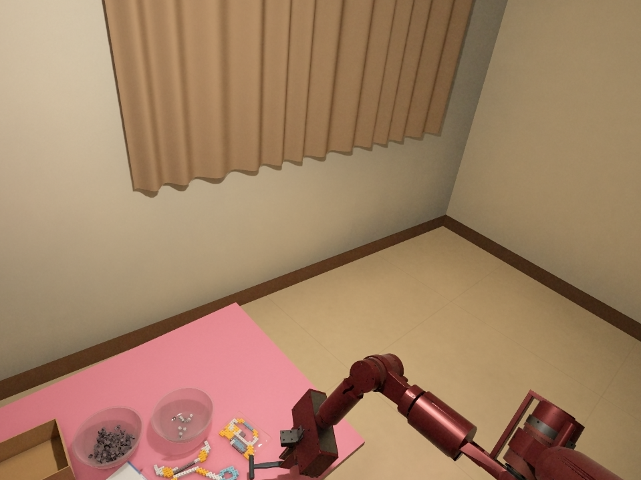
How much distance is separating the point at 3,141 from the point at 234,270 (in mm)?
1070

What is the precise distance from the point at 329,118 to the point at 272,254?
2.443 ft

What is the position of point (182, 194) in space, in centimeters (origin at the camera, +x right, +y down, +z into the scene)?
(-55.4, -18.2, 171.6)

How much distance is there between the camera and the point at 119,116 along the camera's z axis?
1.431 meters

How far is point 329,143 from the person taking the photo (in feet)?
6.606

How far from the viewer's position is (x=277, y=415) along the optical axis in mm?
1059

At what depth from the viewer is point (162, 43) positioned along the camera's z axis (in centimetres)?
134.8

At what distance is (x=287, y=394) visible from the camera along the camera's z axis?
43.83 inches

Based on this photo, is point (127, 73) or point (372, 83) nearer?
point (127, 73)

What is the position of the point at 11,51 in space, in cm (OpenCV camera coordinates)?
(-85.1, -51.8, 118.1)

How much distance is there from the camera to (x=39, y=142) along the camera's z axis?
132.8 centimetres

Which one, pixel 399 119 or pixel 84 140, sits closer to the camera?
pixel 84 140

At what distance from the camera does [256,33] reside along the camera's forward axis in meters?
1.493

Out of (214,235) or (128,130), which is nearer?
(128,130)

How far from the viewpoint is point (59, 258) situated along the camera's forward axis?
1.539 meters

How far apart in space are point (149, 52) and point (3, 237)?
76.6 cm

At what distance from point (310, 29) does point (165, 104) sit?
2.008 ft
